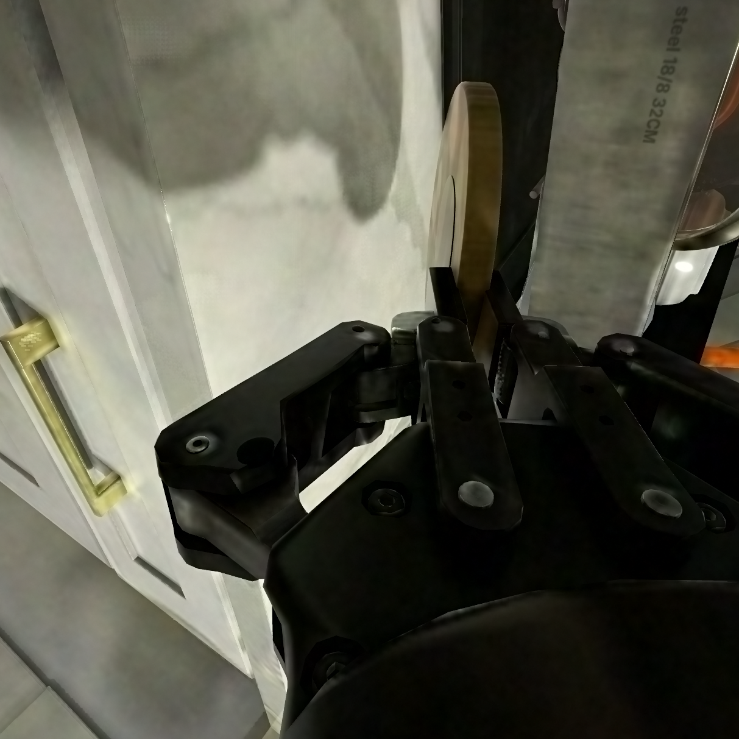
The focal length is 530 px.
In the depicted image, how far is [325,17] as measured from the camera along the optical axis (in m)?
0.199

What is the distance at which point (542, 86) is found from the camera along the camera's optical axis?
40.3cm

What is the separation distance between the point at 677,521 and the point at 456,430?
33 millimetres

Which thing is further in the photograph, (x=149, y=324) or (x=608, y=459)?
(x=149, y=324)

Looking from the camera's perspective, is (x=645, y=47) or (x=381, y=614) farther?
(x=645, y=47)

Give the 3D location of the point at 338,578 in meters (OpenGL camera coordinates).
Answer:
(-0.004, -0.028, -0.071)

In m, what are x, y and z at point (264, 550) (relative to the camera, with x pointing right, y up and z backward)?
(-0.016, -0.028, -0.082)

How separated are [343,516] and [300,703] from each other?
2.7cm

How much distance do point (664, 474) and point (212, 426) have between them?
0.074m

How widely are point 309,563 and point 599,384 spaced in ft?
0.209

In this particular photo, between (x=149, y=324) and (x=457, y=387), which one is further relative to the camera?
(x=149, y=324)

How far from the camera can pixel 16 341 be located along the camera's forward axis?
285 millimetres

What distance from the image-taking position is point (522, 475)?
0.292 ft

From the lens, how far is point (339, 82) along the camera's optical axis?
218 millimetres

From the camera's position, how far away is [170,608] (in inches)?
19.22

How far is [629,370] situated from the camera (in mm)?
119

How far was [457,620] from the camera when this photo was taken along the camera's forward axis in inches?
1.81
